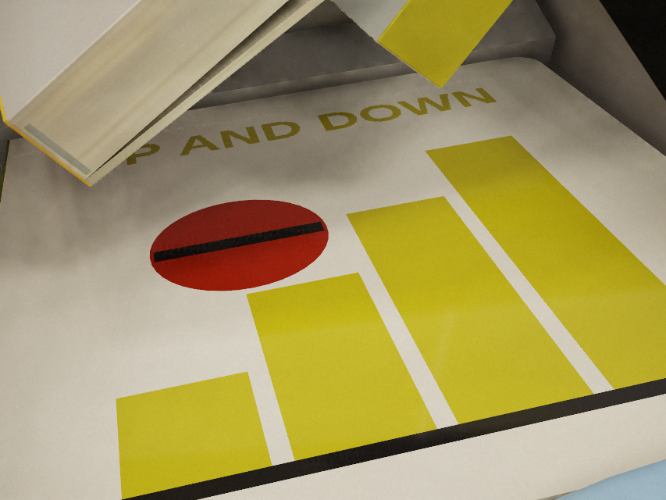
Please determine how far apart the surface at (520, 7) and the surface at (1, 40) are. Answer: approximately 9.8 centimeters
How long would a straight line from the surface at (621, 262) to the surface at (461, 249) be? Answer: approximately 1.8 centimeters
Could you figure out which of the surface at (1, 40) and the surface at (520, 7) is farther away? Answer: the surface at (520, 7)
For this image, determine the depth of the surface at (461, 249). Answer: approximately 11.1 centimeters
How far does the surface at (169, 417) lie from the point of view of this shot? Answer: approximately 8.9 centimeters
For this image, determine the depth of the surface at (513, 309). Answer: approximately 9.9 centimeters
How far does the surface at (513, 309) sit from the surface at (611, 244)? Answer: approximately 1.7 centimeters
